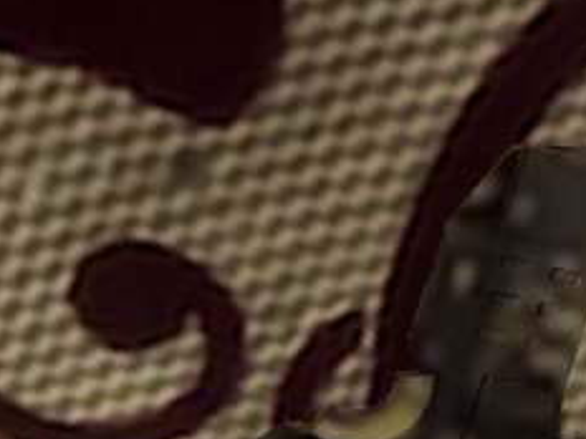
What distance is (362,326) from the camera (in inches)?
5.32

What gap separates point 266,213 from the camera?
13.0 cm

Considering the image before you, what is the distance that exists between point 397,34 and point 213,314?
3.2cm

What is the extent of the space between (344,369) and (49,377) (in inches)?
1.15

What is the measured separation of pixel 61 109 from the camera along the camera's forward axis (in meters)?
0.125

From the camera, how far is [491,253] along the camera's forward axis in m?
0.090

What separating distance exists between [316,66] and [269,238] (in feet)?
0.056

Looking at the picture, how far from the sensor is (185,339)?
0.440ft

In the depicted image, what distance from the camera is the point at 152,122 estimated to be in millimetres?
127

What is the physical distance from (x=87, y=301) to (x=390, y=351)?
0.030 meters

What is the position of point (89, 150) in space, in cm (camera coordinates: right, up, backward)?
(-1.9, 0.6, -12.7)

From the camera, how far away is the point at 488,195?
0.088 metres

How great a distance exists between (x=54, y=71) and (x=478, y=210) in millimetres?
50

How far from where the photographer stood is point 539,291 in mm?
91

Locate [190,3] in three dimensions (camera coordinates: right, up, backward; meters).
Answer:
(-0.009, 0.019, -0.123)

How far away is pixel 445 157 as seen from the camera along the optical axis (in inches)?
5.11

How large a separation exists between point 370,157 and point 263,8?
17 millimetres

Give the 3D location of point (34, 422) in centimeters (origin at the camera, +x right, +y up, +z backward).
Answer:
(-2.6, -2.0, -13.5)
